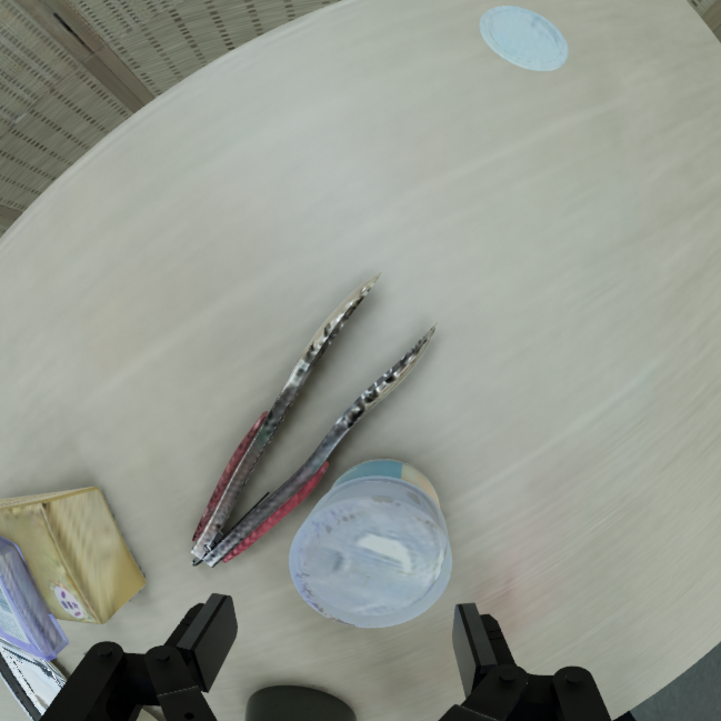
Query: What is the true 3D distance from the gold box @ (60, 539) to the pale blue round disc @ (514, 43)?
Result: 47.6 cm
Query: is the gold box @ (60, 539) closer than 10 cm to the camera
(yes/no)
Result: no
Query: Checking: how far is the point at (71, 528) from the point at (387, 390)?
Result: 23.1 cm
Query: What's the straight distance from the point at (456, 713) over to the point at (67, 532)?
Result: 25.2 cm
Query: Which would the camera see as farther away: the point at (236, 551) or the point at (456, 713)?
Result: the point at (236, 551)
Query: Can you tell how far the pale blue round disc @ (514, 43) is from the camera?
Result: 21.8 cm
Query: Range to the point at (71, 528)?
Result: 20.1 cm
